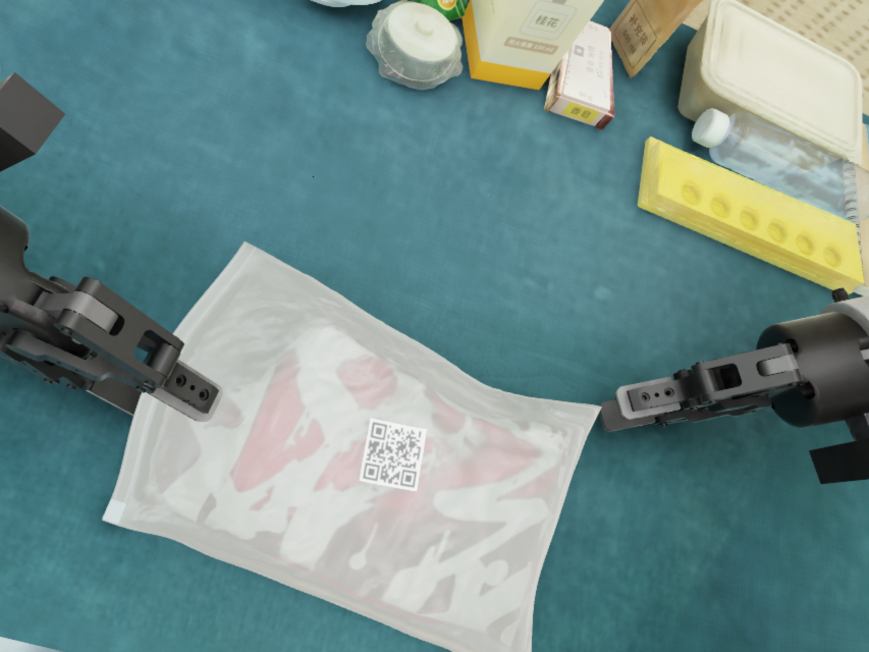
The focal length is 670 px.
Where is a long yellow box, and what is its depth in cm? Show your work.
Position in the image: (806, 249)
Edge pixels: (641, 170), (861, 264)
Size in the image = sqrt((861 - 641)^2 + (264 - 170)^2) = 239 px
Actual size ≈ 23.7 cm
Depth = focal length * actual size / size in the image = 670 * 23.7 / 239 = 66.4 cm
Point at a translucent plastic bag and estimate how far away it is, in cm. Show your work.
Position in the image: (386, 506)
Edge pixels: (309, 593), (406, 335)
Size in the image = sqrt((406 - 309)^2 + (593 - 335)^2) = 276 px
Actual size ≈ 16.8 cm
Depth = focal length * actual size / size in the image = 670 * 16.8 / 276 = 40.8 cm
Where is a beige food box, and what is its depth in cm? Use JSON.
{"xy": [694, 90], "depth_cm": 64.2}
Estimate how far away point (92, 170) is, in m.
0.47
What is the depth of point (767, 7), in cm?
107.8
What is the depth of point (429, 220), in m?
0.54
